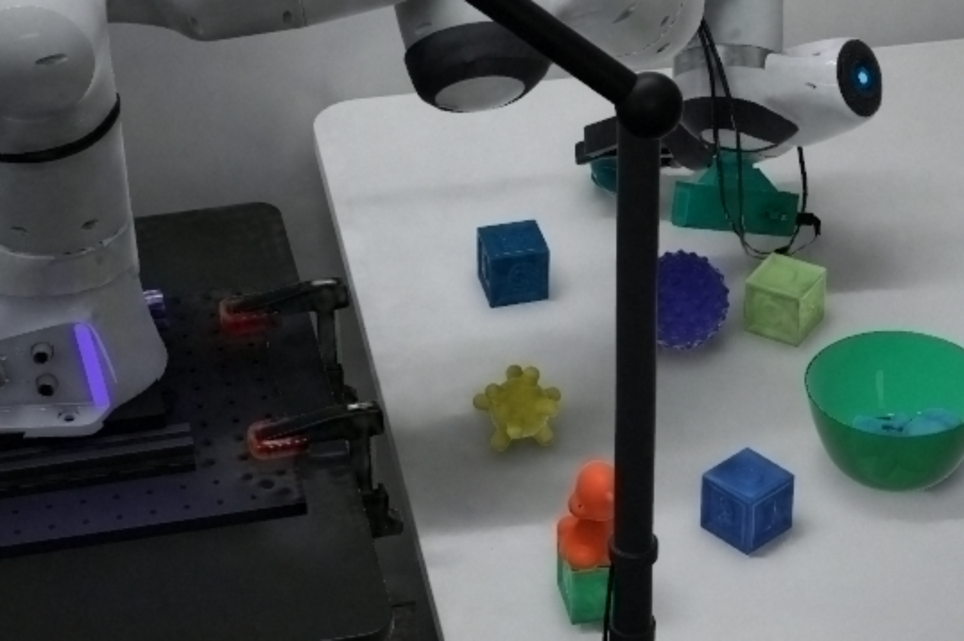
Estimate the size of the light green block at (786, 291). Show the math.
Physical size ≈ 7.4 cm
Edges: (772, 339), (796, 259)
Apparent size = √((796 − 772)² + (339 − 259)²) = 84 px
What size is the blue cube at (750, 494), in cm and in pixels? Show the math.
Physical size ≈ 7.3 cm
Edges: (723, 540), (770, 461)
Apparent size = √((770 − 723)² + (540 − 461)²) = 92 px
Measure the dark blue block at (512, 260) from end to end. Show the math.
Physical size ≈ 7.3 cm
Edges: (507, 224), (519, 304)
Apparent size = √((519 − 507)² + (304 − 224)²) = 81 px
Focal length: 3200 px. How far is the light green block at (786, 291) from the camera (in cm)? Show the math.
Depth = focal length × physical size ÷ apparent size = 3200 × 7.4 ÷ 84 = 281.9 cm
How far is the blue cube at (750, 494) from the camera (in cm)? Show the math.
Depth = focal length × physical size ÷ apparent size = 3200 × 7.3 ÷ 92 = 253.9 cm
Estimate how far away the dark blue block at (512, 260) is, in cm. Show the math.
Depth = focal length × physical size ÷ apparent size = 3200 × 7.3 ÷ 81 = 288.4 cm
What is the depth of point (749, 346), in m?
2.799
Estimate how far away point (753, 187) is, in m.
2.870
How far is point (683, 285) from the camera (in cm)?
274.7
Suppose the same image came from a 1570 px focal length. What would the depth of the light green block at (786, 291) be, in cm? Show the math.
Depth = focal length × physical size ÷ apparent size = 1570 × 7.4 ÷ 84 = 138.3 cm
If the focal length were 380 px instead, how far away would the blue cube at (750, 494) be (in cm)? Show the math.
Depth = focal length × physical size ÷ apparent size = 380 × 7.3 ÷ 92 = 30.2 cm
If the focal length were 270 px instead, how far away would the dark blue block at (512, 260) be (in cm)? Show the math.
Depth = focal length × physical size ÷ apparent size = 270 × 7.3 ÷ 81 = 24.3 cm
